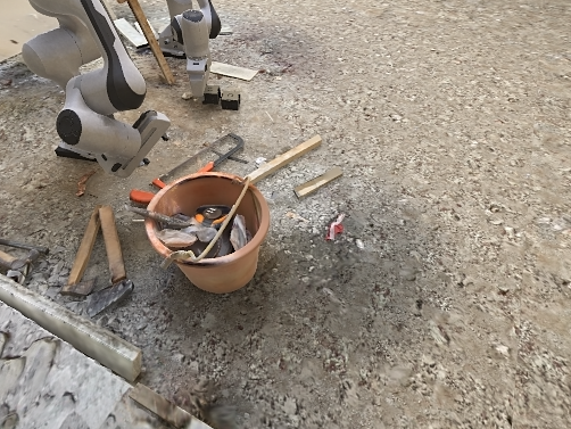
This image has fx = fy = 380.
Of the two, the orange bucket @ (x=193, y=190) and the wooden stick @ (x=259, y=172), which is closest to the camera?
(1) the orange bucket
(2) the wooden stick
(1) the orange bucket
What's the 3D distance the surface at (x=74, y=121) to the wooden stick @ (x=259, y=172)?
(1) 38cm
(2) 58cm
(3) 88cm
(2) 58cm
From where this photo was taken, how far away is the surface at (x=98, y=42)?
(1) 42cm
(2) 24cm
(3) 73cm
(3) 73cm
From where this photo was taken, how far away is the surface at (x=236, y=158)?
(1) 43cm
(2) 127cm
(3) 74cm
(2) 127cm
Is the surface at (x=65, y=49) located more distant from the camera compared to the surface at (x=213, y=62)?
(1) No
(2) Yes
(1) No
